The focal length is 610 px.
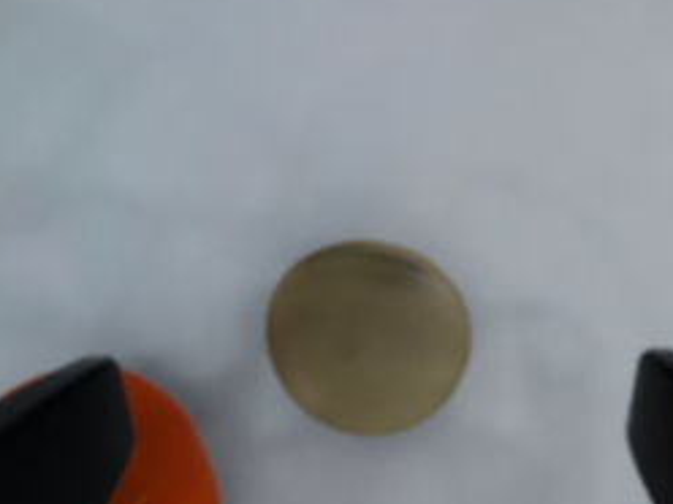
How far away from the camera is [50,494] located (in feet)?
0.32

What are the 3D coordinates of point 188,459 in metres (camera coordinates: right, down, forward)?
(-0.044, 0.066, 0.192)

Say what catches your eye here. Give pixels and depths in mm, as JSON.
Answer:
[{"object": "round tan food", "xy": [413, 337], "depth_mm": 189}]

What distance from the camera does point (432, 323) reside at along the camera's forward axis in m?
0.19

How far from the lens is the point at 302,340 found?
7.80 inches

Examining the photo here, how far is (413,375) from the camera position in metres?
0.19

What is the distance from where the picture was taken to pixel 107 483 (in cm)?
11.3

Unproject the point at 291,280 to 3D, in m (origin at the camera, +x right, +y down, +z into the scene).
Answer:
(-0.013, 0.011, 0.205)

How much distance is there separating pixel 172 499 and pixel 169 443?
17 mm

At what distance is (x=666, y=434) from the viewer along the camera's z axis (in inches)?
3.75

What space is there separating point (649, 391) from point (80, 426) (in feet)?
0.32

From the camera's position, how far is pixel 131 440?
0.12 metres

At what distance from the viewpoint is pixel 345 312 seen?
0.19 meters
